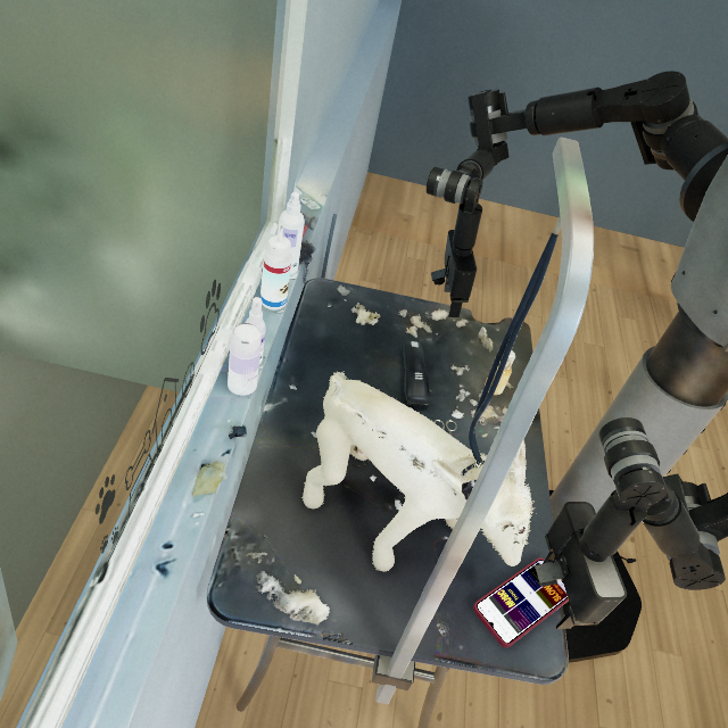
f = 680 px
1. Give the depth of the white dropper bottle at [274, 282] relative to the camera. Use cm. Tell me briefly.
The z-distance from the camera to the white dropper bottle at [274, 282] is 126.9 centimeters.
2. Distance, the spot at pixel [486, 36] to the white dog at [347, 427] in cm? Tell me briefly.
From the spot at pixel [486, 36] to the white dog at [347, 427] it is 238.3 centimeters.
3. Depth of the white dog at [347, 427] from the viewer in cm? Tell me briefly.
The z-distance from the camera to the white dog at [347, 427] is 108.4 centimeters.
